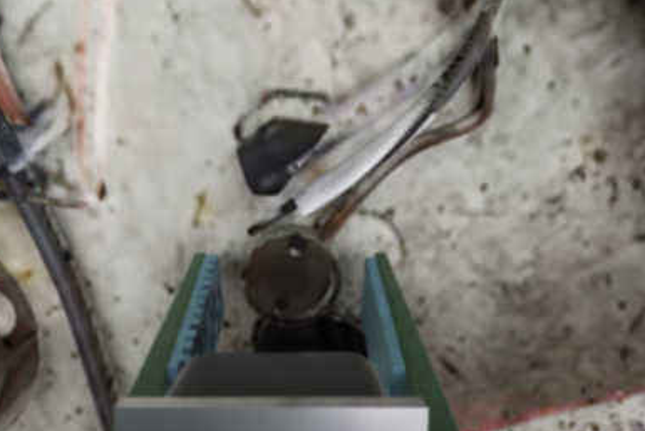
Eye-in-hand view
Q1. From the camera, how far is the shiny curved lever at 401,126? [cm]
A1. 12.7

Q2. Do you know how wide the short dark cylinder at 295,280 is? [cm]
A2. 3.2

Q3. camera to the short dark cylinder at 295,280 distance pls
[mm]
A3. 150

